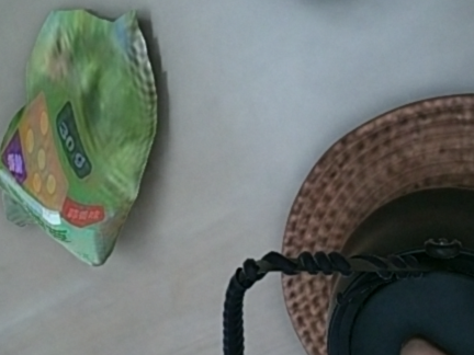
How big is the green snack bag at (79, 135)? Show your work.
Physical size ~ 10.2 cm
Edges: (47, 233), (118, 18)
Size in the image = sqrt((118 - 47)**2 + (233 - 18)**2) = 226 px
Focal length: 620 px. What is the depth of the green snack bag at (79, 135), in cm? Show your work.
Distance = focal length * physical size / size in the image = 620 * 10.2 / 226 = 28.0 cm
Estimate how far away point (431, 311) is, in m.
0.206
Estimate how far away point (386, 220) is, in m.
0.237
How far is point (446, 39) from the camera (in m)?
0.251
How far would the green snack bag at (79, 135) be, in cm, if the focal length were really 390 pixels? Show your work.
Distance = focal length * physical size / size in the image = 390 * 10.2 / 226 = 17.6 cm
